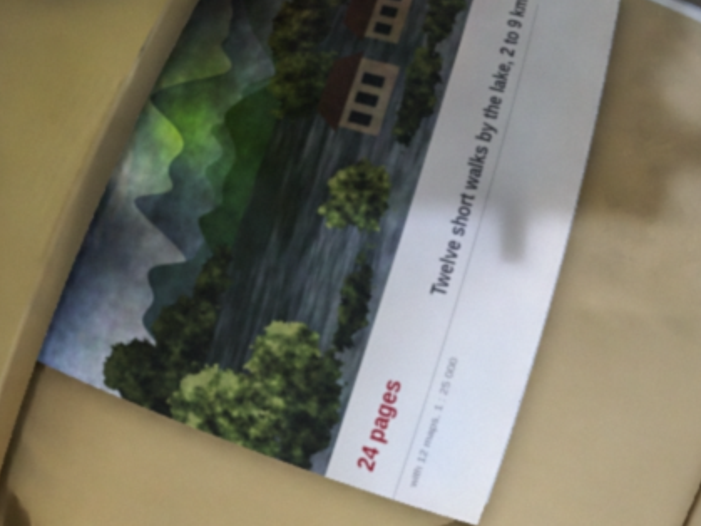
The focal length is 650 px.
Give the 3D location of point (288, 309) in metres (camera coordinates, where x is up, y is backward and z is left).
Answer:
(-0.017, -0.239, 0.023)

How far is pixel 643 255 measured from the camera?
0.737ft

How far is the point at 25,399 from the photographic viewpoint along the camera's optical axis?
10.05 inches

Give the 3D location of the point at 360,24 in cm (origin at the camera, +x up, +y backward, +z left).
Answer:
(9.7, -25.0, -0.4)

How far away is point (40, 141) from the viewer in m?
0.229

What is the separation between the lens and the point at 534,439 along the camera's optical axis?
22.2 centimetres

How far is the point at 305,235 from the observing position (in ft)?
0.793

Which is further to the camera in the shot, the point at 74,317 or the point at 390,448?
the point at 74,317

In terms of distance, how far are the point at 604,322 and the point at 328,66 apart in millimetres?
146

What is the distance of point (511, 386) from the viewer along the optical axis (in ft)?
0.732

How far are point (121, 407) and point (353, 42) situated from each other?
0.175 meters

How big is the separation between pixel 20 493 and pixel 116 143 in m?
0.160

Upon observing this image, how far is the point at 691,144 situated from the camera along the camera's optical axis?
227 mm

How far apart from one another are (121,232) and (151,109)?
53mm

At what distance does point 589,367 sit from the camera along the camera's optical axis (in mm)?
222

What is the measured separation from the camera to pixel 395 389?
0.229 metres

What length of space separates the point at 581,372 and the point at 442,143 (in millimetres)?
100

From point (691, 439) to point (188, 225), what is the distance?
21.1 cm

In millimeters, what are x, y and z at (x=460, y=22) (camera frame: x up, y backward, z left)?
(97, -245, -44)
